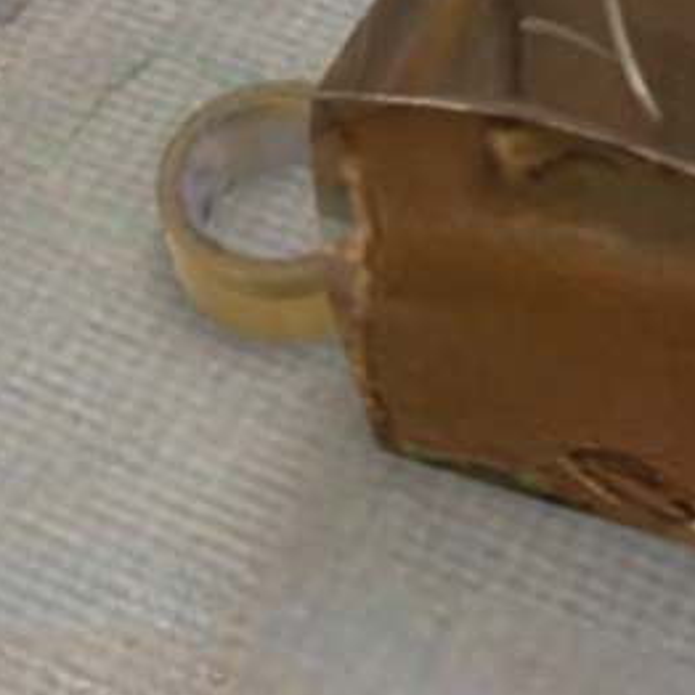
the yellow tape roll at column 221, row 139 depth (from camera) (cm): 86
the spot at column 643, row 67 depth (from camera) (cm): 82
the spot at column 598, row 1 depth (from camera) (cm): 79
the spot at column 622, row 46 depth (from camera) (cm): 55
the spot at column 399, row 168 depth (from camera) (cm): 63
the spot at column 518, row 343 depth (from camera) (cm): 69
